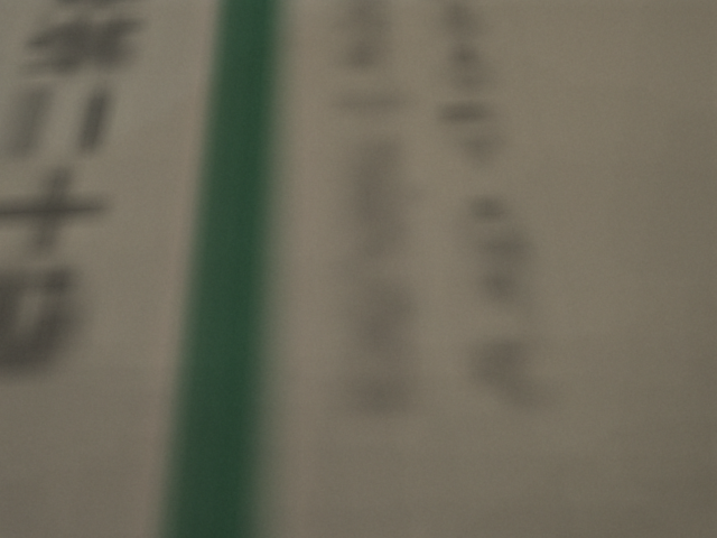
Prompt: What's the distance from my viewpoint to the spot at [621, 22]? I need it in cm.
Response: 6.3 cm

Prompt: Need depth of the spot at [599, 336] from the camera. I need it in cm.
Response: 4.8 cm

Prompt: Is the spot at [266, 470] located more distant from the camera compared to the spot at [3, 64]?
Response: no

